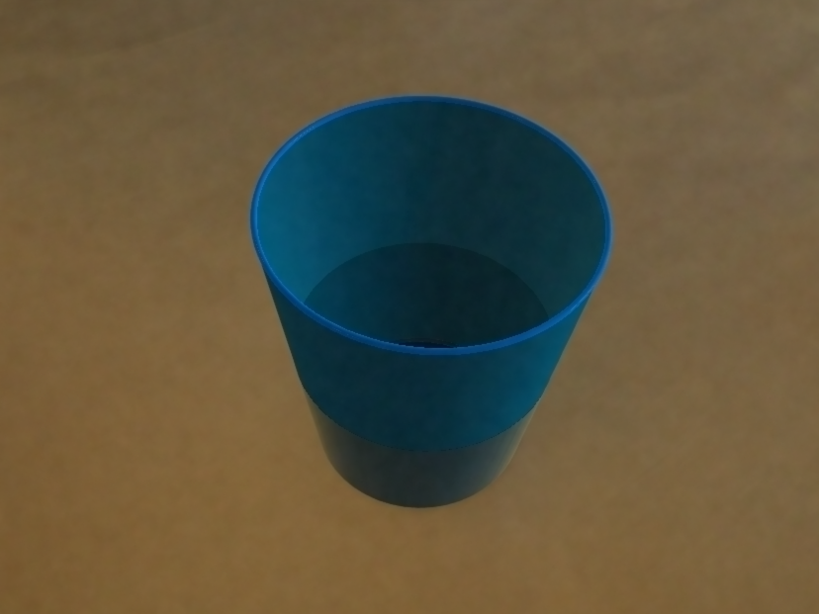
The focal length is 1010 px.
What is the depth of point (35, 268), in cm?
30.7
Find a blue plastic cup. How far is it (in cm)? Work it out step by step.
Location: (436, 341)
Edge pixels: (388, 98), (510, 460)
Span in the image = sqrt((510 - 388)^2 + (460 - 98)^2) = 382 px
True span: about 9.6 cm
Distance = focal length * true span / span in the image = 1010 * 9.6 / 382 = 25.4 cm
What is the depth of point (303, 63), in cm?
38.7
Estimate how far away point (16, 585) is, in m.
0.242
